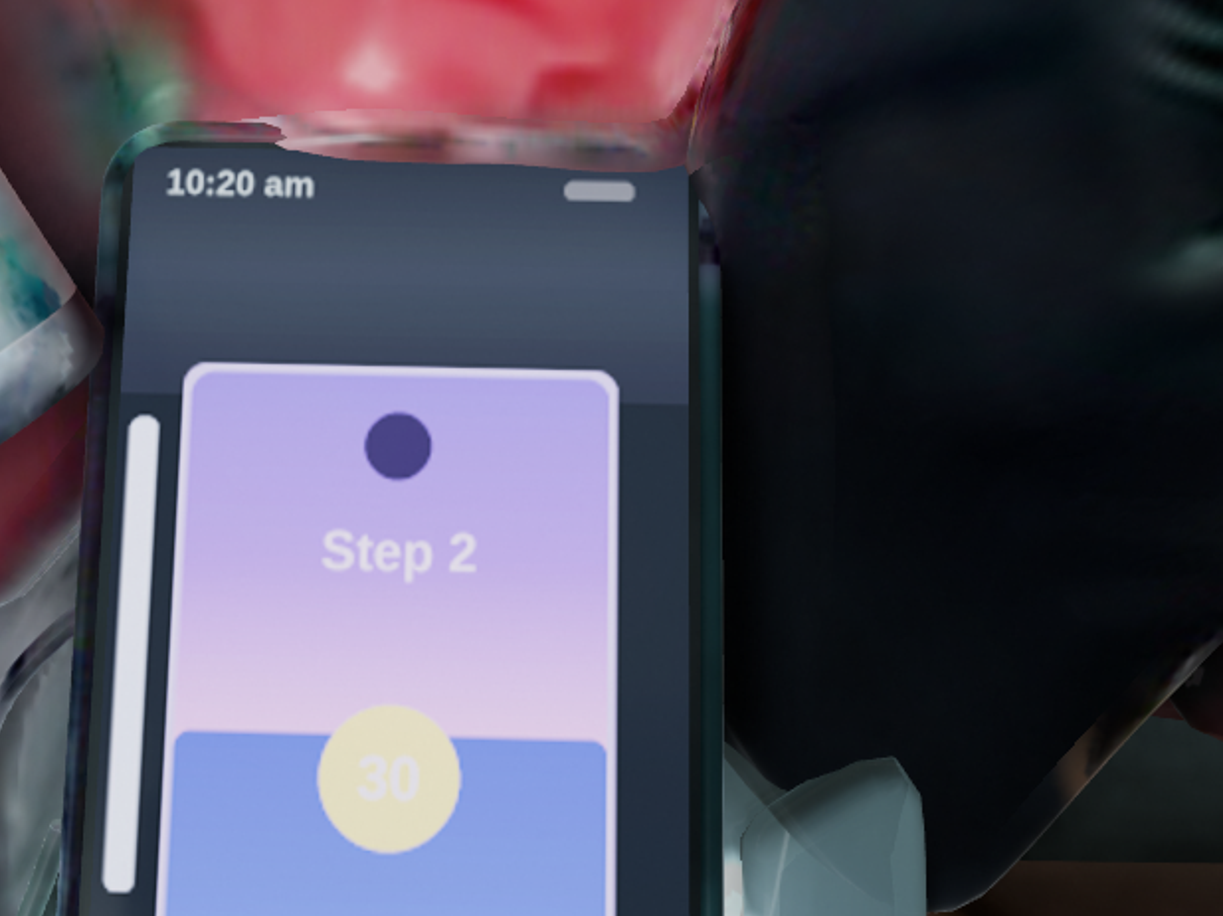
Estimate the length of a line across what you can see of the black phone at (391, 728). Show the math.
Real size ≈ 8.0 cm
Opposite edges: (67, 728), (723, 728)
Size in the image = 723 - 67 = 656 px
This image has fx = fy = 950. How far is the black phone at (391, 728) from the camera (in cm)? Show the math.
Depth = focal length * real size / size in the image = 950 * 8.0 / 656 = 11.6 cm
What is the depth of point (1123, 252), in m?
0.089
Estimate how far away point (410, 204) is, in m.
0.123
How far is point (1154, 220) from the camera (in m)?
0.086
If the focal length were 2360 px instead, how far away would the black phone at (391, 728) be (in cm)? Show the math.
Depth = focal length * real size / size in the image = 2360 * 8.0 / 656 = 28.8 cm
